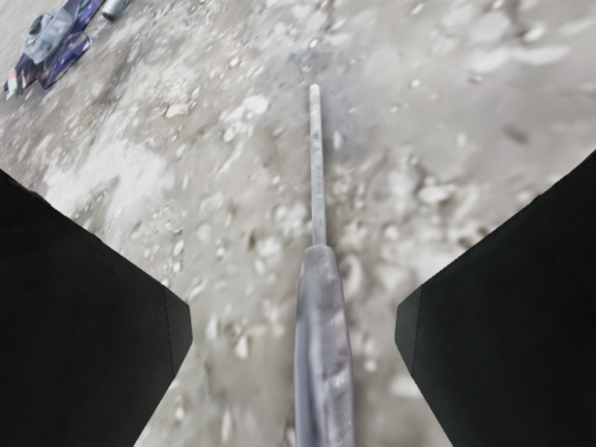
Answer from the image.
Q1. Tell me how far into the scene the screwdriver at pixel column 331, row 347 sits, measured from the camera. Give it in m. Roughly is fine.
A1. 0.14 meters.

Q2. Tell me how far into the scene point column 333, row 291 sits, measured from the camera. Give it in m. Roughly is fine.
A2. 0.15 meters.

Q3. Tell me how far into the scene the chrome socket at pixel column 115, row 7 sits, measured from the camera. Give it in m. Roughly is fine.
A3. 0.56 meters.

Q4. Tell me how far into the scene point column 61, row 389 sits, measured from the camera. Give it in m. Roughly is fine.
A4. 0.04 meters.

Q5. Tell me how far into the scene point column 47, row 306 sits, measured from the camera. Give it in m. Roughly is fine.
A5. 0.04 meters.

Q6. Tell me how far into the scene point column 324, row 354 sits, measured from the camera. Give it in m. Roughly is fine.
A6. 0.14 meters.

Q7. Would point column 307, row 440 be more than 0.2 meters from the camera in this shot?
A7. No.

